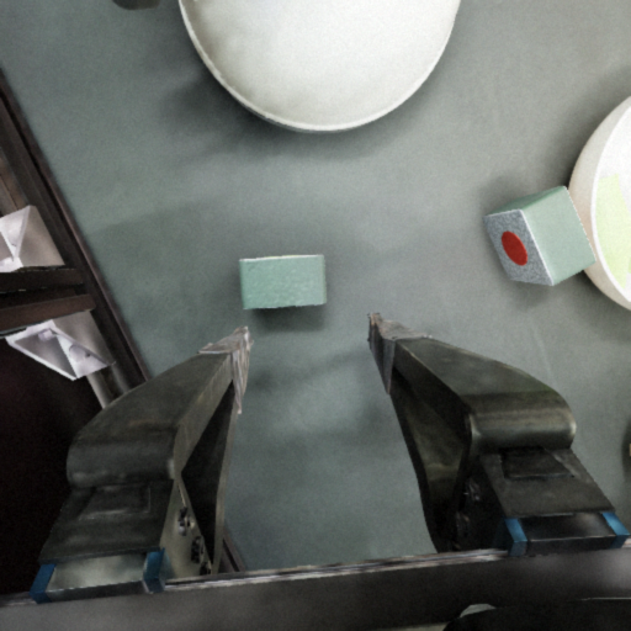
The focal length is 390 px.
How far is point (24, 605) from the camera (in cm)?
5.8
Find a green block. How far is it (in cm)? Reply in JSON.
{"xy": [293, 276], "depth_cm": 16.6}
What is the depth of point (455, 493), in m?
0.087
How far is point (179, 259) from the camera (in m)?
0.199
